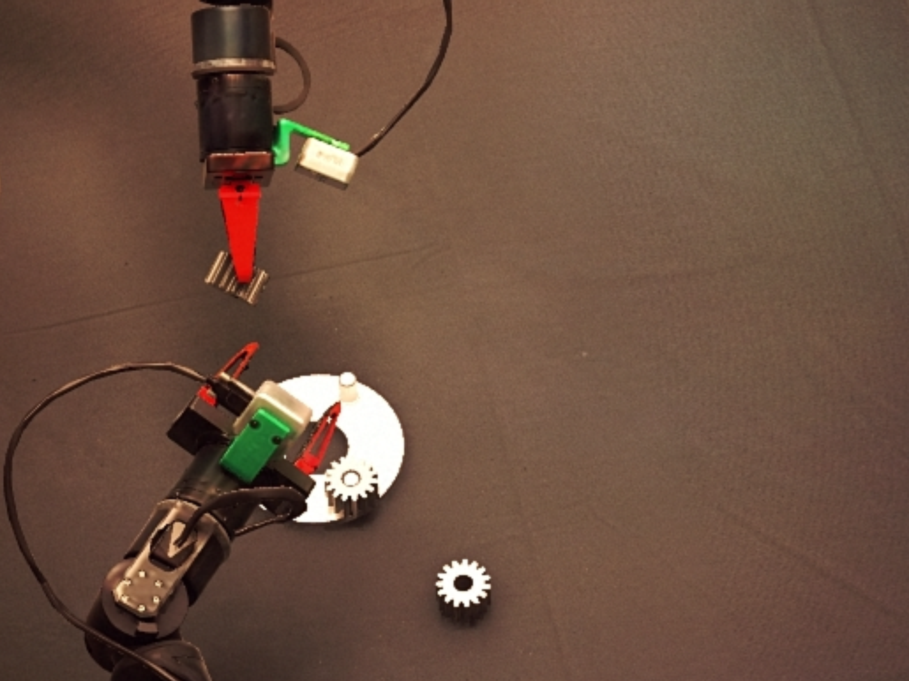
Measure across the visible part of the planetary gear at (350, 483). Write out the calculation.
Real size ≈ 4.4 cm
Edge pixels: (348, 460), (355, 516)
Size in the image = √((355 - 348)² + (516 - 460)²) = 56 px
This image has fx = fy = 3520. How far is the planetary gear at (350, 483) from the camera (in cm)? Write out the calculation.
Distance from the camera = focal length × real size / size in the image = 3520 × 4.4 / 56 = 276.6 cm
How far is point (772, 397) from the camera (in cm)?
281.9
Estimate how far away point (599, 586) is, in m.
2.724
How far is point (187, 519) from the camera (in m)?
2.447
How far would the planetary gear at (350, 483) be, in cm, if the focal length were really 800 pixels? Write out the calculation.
Distance from the camera = focal length × real size / size in the image = 800 × 4.4 / 56 = 62.9 cm
